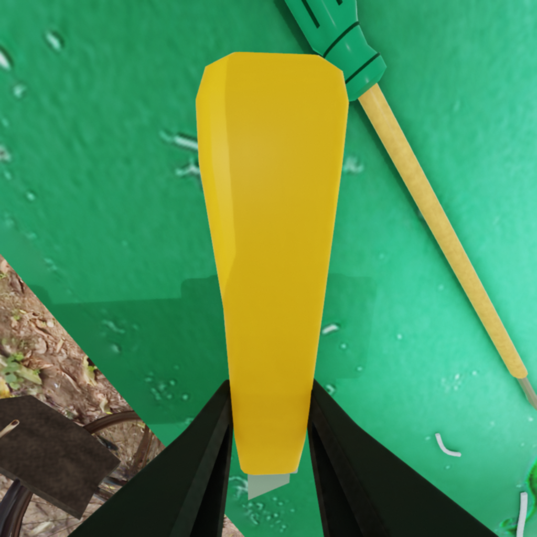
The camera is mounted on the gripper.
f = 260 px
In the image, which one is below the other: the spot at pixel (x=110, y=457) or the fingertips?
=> The spot at pixel (x=110, y=457).
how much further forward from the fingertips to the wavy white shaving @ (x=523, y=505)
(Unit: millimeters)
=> 40 mm.
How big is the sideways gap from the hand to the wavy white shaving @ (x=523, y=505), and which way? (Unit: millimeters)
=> Right: 191 mm.
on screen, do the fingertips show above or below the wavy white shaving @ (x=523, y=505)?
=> Above.
